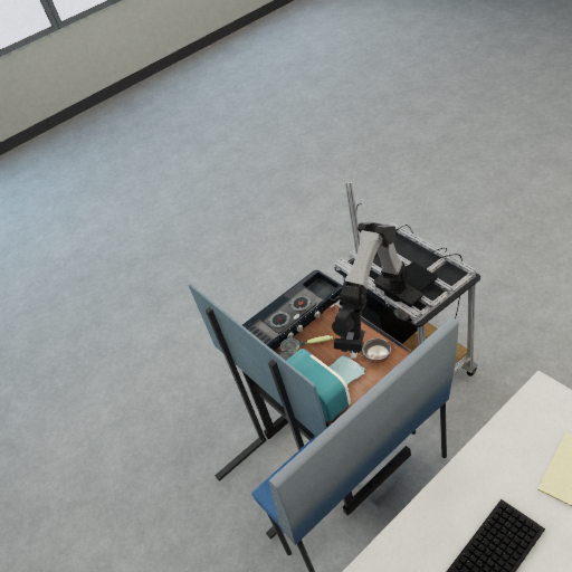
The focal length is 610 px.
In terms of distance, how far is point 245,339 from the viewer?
6.909ft

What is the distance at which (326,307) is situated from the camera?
2.385 meters

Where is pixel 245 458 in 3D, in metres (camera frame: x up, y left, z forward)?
(-0.787, 0.186, 2.774)

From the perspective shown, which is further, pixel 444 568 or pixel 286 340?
pixel 286 340

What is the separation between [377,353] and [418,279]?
386 mm

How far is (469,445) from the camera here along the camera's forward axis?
183.5cm

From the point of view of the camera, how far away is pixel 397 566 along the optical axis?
5.346 feet

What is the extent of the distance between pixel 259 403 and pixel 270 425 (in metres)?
0.185

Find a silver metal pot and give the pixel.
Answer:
(374,350)

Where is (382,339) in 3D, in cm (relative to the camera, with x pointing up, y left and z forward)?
(-19.1, -34.8, 218.7)

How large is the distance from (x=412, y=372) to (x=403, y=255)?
2.597 feet

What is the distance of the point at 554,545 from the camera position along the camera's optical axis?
1590 millimetres

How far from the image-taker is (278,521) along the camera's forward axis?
1994 mm

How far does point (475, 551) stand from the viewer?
63.26 inches

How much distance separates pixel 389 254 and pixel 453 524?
89.2 centimetres

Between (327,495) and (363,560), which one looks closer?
(363,560)

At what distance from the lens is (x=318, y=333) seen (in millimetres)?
2308

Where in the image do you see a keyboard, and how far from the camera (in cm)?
[517,533], 161.7 cm
